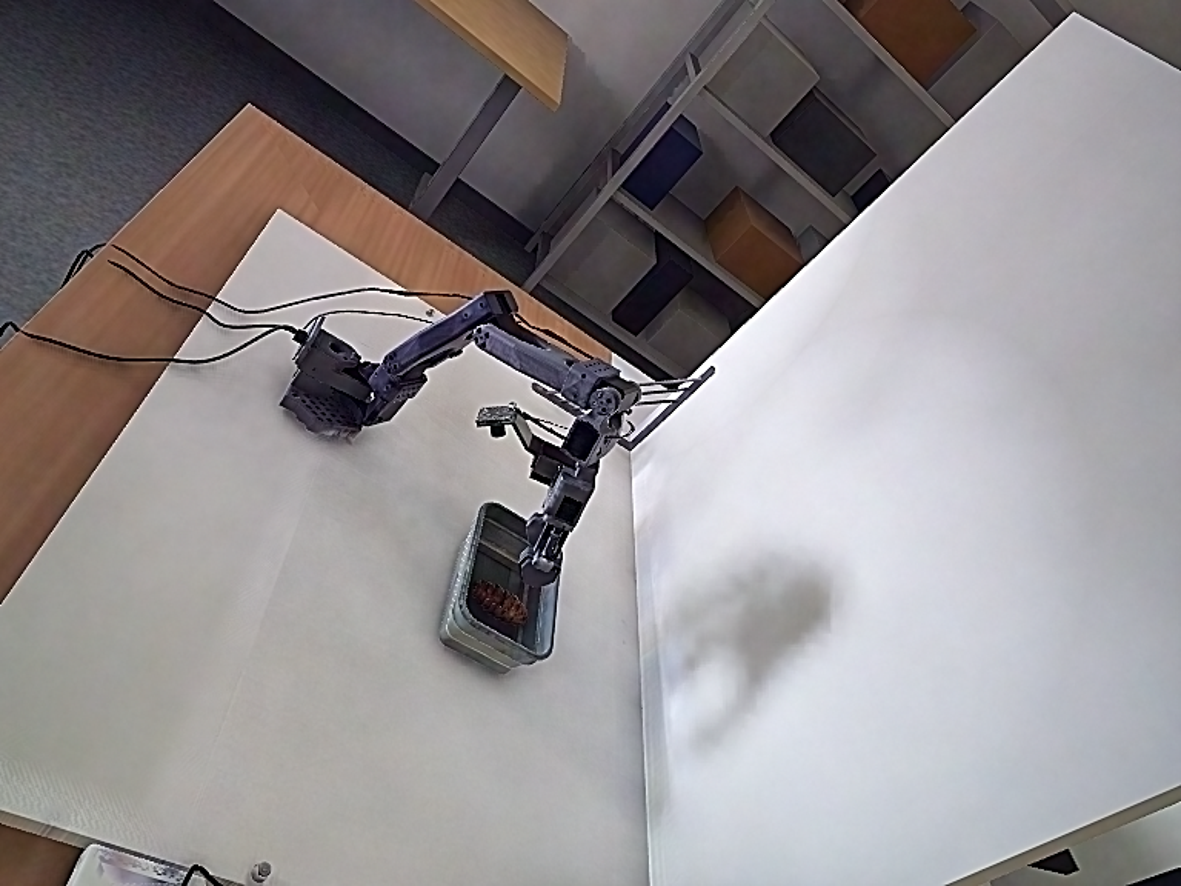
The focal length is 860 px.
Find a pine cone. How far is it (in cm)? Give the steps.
Pixel: (509, 603)
Endpoints: (473, 588), (527, 620)
Size in pixels = √((527 − 473)² + (620 − 588)²) = 63 px
Real size ≈ 6.5 cm
Depth = focal length × real size / size in pixels = 860 × 6.5 / 63 = 88.7 cm
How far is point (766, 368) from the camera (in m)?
1.121
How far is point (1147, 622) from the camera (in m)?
0.567
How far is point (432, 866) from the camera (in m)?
0.688
